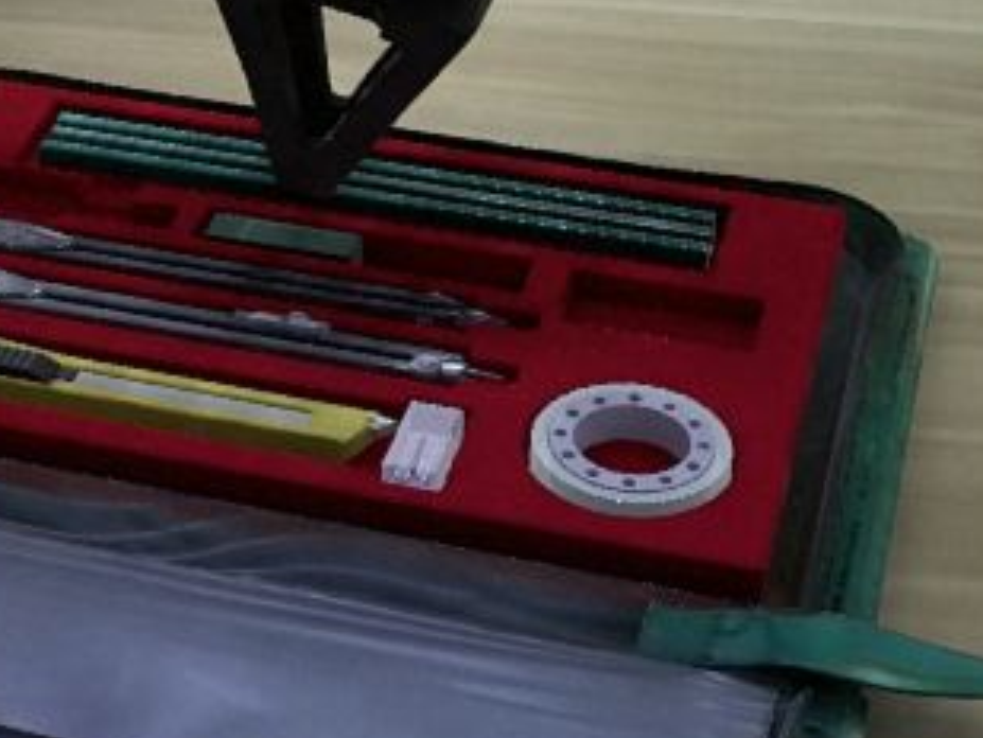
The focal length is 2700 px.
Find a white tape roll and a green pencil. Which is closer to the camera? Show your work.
White tape roll: at (558, 443), depth ≈ 60.0 cm
Green pencil: at (532, 211), depth ≈ 69.3 cm
Depths: 60.0 < 69.3
Closer to the camera: white tape roll
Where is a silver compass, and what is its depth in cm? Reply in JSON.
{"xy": [23, 236], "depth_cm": 68.1}
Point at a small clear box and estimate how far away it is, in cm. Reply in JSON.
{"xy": [431, 450], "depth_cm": 60.2}
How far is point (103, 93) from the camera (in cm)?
75.4
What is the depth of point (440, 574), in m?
0.580
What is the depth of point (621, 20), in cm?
81.9
